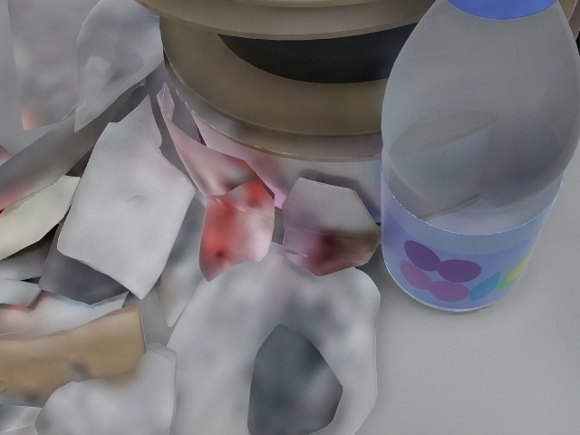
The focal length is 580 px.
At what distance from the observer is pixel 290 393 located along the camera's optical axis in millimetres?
236

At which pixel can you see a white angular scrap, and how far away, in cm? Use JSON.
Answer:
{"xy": [130, 236], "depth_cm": 26.7}

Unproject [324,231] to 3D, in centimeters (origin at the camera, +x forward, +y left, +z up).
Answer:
(26.2, -1.6, -0.6)

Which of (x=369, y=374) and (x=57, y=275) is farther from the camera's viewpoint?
(x=57, y=275)

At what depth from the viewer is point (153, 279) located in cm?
25.8

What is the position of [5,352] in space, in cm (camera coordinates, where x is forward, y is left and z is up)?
(25.0, 12.2, -5.8)

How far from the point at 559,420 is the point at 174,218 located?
0.596ft

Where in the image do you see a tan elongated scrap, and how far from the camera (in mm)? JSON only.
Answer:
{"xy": [35, 364], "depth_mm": 251}

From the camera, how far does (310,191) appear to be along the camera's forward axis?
243 mm

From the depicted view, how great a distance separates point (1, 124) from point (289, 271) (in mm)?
216

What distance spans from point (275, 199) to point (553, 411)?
5.87 inches

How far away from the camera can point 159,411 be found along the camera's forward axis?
0.792ft

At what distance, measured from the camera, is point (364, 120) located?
0.235m

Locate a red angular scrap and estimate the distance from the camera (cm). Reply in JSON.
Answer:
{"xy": [250, 211], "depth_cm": 24.9}

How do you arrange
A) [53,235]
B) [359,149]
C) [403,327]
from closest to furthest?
[359,149], [403,327], [53,235]

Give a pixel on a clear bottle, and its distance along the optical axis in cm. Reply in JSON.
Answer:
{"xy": [445, 100], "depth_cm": 15.7}

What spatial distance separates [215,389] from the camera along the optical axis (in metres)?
0.253

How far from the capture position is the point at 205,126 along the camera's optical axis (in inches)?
10.68

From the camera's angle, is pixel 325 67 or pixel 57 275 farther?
pixel 57 275

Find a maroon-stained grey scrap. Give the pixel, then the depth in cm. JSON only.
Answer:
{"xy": [351, 227], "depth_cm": 25.7}

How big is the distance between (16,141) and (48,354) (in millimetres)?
158

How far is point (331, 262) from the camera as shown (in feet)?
0.841
